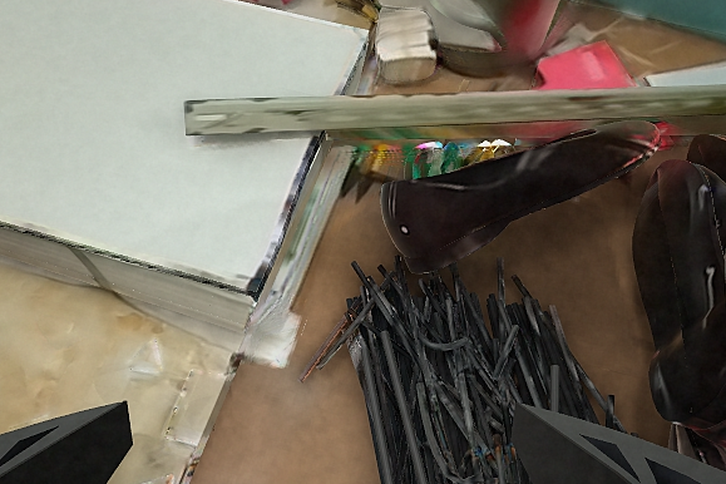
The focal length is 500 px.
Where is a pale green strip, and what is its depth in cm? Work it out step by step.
Pixel: (447, 110)
Opposite edges: (500, 91), (501, 137)
Apparent size = √((501 − 500)² + (137 − 91)²) = 46 px
Physical size ≈ 3.7 cm
Distance = focal length × physical size / apparent size = 500 × 3.7 / 46 = 40.2 cm
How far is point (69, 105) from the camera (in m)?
0.395
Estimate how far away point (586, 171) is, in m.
0.352
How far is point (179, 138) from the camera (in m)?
0.379
